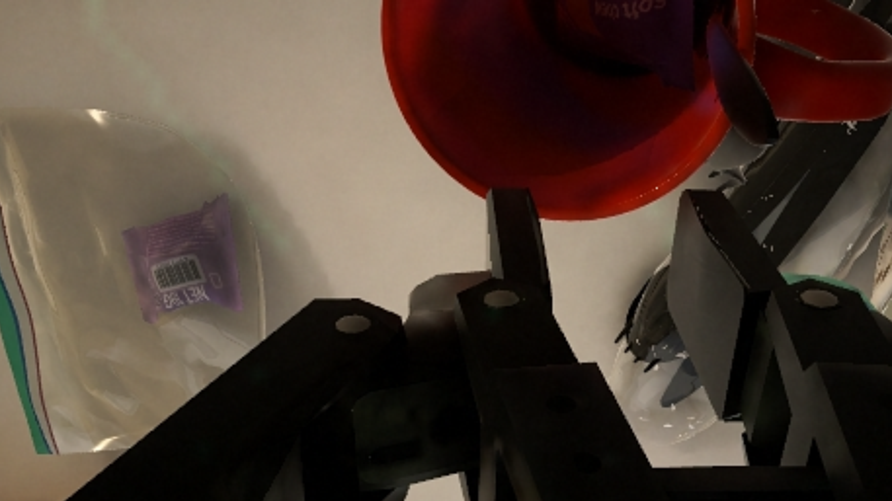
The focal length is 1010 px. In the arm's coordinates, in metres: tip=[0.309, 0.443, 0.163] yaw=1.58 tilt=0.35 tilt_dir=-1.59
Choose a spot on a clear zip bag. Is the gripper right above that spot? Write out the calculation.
Clear zip bag: pixel (114, 223)
Spot straight below the gripper: (688, 54)
Gap right in the image ≈ -0.222 m
Gap up in the image ≈ -0.097 m
Image right, in the arm's axes = (cos(yaw), sin(yaw)) = (cos(1.58), sin(1.58)) = (-0.009, 1.000)
Image up, in the arm's axes = (-sin(yaw), cos(yaw)) = (-1.000, -0.009)
Move = gap right × image right + gap up × image up = -0.222 × (-0.009, 1.000) + (-0.097) × (-1.000, -0.009) = (0.099, -0.221) m
Goal = tip + move = (0.309, 0.443) + (0.099, -0.221) = (0.408, 0.222) m
Length of the move = √(0.099² + (-0.221)²) = 0.242 m
Lined up (within 0.02 m)? 0.242 ≥ 0.02, so no
